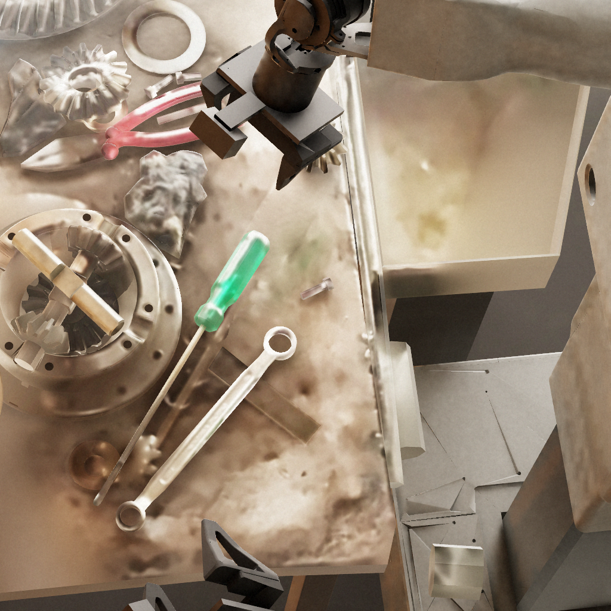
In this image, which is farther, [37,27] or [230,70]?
[37,27]

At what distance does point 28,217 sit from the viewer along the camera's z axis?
2.025 m

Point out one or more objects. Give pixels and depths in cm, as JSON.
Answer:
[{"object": "silver wrench", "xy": [181, 453], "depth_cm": 201.3}, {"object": "dished washer", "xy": [79, 475], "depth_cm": 200.6}, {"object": "crumpled grey rag", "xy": [172, 206], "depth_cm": 209.5}, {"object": "flat washer", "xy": [199, 28], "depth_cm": 219.0}, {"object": "notched metal shaft", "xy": [36, 247], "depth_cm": 198.2}, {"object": "green screwdriver", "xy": [247, 267], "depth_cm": 207.1}]

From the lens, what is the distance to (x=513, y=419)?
100.33 inches

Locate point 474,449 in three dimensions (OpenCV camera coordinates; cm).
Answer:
(19.8, 16.9, 253.1)

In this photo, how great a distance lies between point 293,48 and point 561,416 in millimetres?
454

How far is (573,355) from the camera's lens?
6.596ft

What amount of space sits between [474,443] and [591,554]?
32.4cm

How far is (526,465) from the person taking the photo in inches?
99.55

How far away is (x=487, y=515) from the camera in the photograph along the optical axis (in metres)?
2.506

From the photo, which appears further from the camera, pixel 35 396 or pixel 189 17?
pixel 189 17

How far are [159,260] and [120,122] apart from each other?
154 mm

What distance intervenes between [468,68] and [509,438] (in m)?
0.779

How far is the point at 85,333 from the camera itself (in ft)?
6.639

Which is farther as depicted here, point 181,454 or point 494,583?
point 494,583

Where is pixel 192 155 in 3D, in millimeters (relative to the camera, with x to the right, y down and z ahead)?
(-110, -147, 2113)

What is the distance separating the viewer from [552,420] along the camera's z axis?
2552 mm

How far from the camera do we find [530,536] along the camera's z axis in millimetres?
2358
